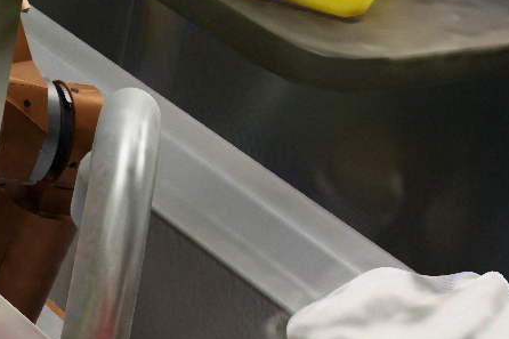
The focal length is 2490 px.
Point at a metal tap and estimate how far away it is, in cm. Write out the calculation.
Pixel: (123, 127)
Edge pixels: (78, 235), (144, 245)
Size in pixels = √((144 - 78)² + (245 - 235)²) = 67 px
Actual size ≈ 1.8 cm
Depth = focal length · actual size / size in pixels = 2490 · 1.8 / 67 = 66.9 cm
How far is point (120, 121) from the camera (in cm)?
68.4
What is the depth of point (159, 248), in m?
1.311
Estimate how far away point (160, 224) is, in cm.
130.8
